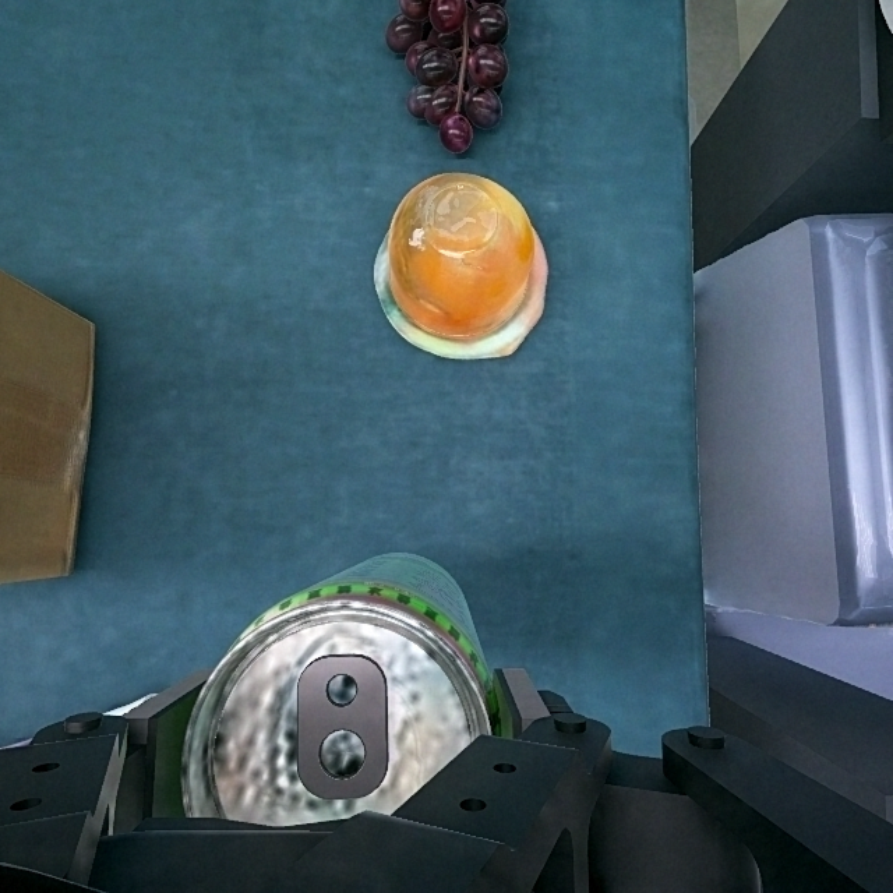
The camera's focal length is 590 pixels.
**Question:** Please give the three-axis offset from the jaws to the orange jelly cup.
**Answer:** The fingertips need to go 3 centimetres to the right, 16 centimetres up and 11 centimetres forward.

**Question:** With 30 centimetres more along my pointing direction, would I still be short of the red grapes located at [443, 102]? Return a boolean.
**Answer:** false

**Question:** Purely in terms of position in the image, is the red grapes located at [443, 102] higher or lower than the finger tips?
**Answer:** The red grapes located at [443, 102] is higher in the image.

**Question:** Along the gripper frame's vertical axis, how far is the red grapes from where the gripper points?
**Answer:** Around 26 centimetres up, I think.

